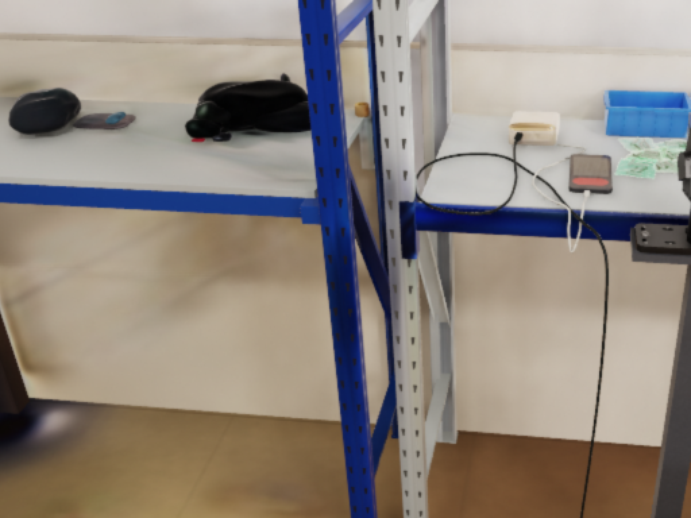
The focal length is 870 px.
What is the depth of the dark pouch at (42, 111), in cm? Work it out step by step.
True span ~ 12.5 cm
Opposite edges: (9, 115), (80, 107)
Span in pixels = sqrt((80 - 9)**2 + (115 - 107)**2) = 71 px
Depth = focal length * true span / span in pixels = 870 * 12.5 / 71 = 153.2 cm
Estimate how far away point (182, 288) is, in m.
1.993
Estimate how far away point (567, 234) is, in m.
1.329
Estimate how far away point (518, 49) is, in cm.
161.8
